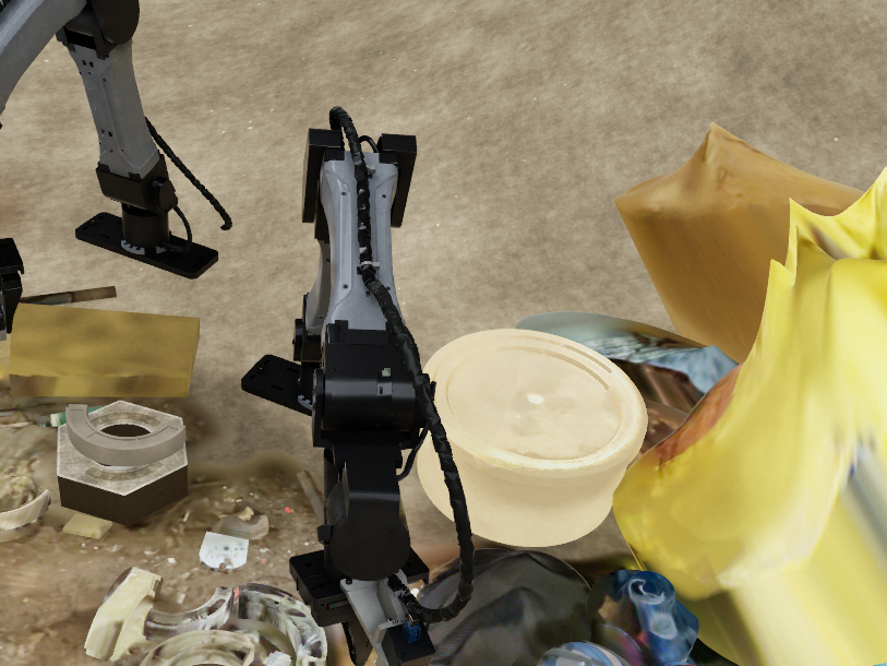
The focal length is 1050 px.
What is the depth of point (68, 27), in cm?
119.1
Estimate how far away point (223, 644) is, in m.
0.956
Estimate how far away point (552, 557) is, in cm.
110.3
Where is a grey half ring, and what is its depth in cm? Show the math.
Pixel: (144, 454)
Edge pixels: (67, 429), (178, 450)
Size in pixels = √((178 − 67)² + (450 − 429)²) = 113 px
True size ≈ 11.5 cm
Depth = focal length × true size / size in pixels = 1050 × 11.5 / 113 = 106.9 cm
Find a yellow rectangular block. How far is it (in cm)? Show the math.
Pixel: (68, 336)
Edge pixels: (9, 348), (193, 363)
Size in pixels = √((193 − 9)² + (363 − 348)²) = 185 px
True size ≈ 21.4 cm
Depth = focal length × true size / size in pixels = 1050 × 21.4 / 185 = 121.5 cm
